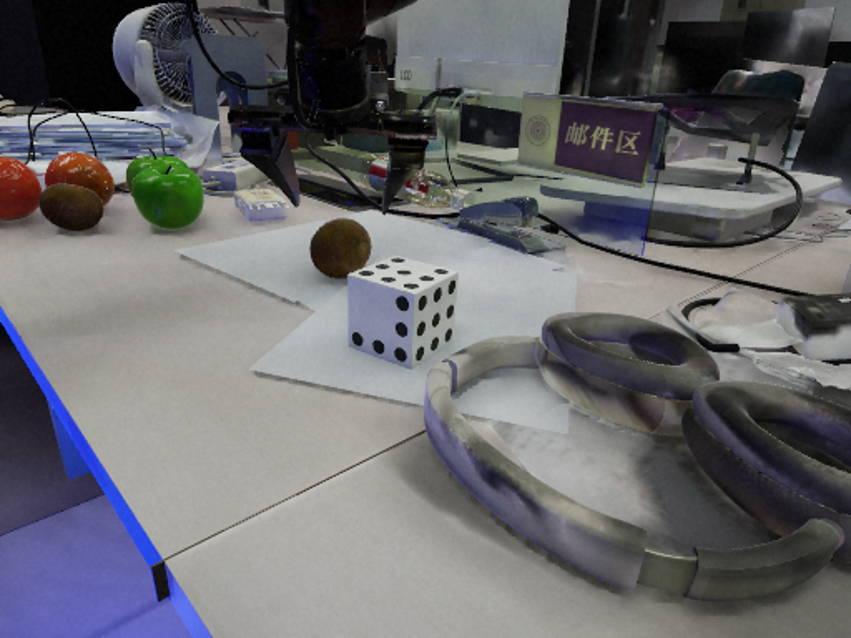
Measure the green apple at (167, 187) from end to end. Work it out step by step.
True size ≈ 8.0 cm
Endpoints: (167, 164), (167, 228)
Size in pixels = 228 - 164 = 64 px
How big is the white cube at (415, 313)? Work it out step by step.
True size ≈ 8.0 cm
Endpoints: (347, 308), (455, 316)
Size in pixels = sqrt((455 - 347)^2 + (316 - 308)^2) = 108 px
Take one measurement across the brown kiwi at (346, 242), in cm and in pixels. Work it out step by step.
True size ≈ 6.0 cm
Endpoints: (319, 269), (363, 226)
Size in pixels = sqrt((363 - 319)^2 + (269 - 226)^2) = 62 px
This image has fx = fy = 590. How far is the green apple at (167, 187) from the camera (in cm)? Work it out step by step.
Depth = focal length * true size / size in pixels = 590 * 8.0 / 64 = 73.8 cm
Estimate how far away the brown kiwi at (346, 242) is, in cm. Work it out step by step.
Depth = focal length * true size / size in pixels = 590 * 6.0 / 62 = 57.1 cm
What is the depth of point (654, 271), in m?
0.645
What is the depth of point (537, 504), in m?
0.253
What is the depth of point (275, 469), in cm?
31.0
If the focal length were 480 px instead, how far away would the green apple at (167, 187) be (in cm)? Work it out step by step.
Depth = focal length * true size / size in pixels = 480 * 8.0 / 64 = 60.0 cm
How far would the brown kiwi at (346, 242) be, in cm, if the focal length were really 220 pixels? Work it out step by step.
Depth = focal length * true size / size in pixels = 220 * 6.0 / 62 = 21.3 cm
